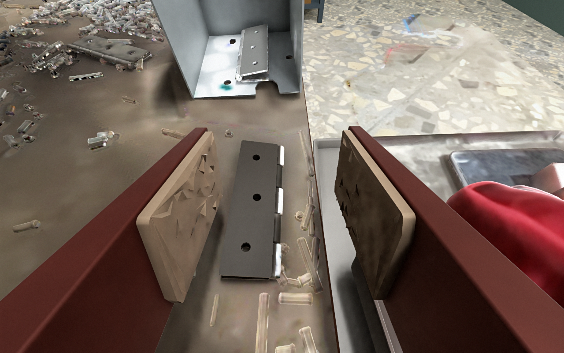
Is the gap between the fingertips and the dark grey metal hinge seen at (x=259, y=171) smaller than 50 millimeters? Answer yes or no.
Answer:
Yes
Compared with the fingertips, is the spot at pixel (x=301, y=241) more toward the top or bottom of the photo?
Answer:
Bottom
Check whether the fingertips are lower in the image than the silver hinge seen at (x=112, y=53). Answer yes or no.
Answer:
Yes
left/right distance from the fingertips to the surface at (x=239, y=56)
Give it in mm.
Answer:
Left 25 millimeters
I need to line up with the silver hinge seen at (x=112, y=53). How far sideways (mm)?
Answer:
Left 113 millimeters
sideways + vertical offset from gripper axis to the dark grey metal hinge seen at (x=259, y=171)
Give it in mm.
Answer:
Left 8 millimeters, then down 14 millimeters
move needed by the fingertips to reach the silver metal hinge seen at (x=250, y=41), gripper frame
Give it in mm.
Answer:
Left 19 millimeters, then up 33 millimeters, then forward 113 millimeters
